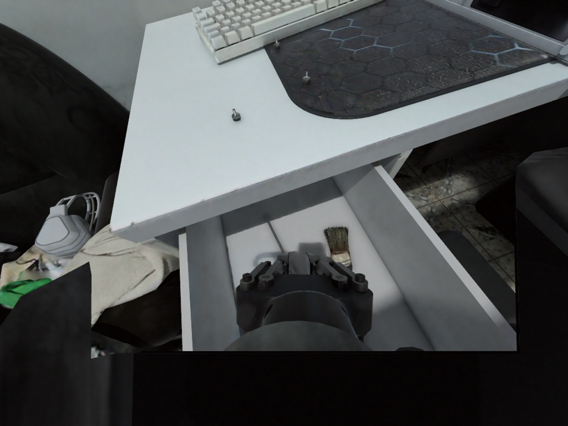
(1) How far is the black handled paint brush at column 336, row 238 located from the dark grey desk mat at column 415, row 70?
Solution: Approximately 26.3 cm
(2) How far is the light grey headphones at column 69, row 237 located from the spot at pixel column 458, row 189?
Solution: Approximately 165.4 cm
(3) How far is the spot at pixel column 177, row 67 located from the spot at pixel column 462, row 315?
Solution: Approximately 54.5 cm
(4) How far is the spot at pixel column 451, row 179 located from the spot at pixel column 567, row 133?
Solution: Approximately 51.7 cm
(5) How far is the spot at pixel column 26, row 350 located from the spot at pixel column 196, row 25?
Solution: Approximately 51.5 cm
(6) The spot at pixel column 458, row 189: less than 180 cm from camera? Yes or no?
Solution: Yes
